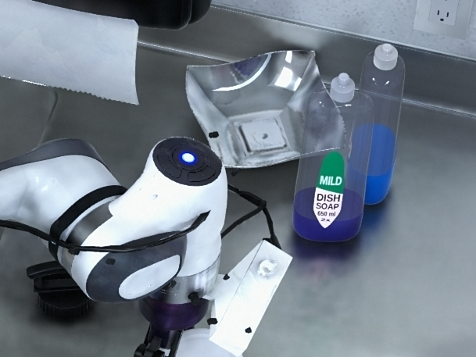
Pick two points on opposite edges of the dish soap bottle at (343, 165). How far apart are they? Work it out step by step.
True span ≈ 8.4 cm
Edge pixels: (299, 160), (368, 169)
Apparent span = sqrt((368 - 299)^2 + (169 - 160)^2) = 70 px
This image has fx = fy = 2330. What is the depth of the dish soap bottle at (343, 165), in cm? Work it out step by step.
Distance = focal length * true span / apparent span = 2330 * 8.4 / 70 = 279.6 cm
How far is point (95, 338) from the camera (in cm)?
280.9
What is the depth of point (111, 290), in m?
2.253
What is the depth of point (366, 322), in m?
2.855
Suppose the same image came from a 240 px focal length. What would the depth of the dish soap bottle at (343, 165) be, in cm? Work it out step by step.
Distance = focal length * true span / apparent span = 240 * 8.4 / 70 = 28.8 cm
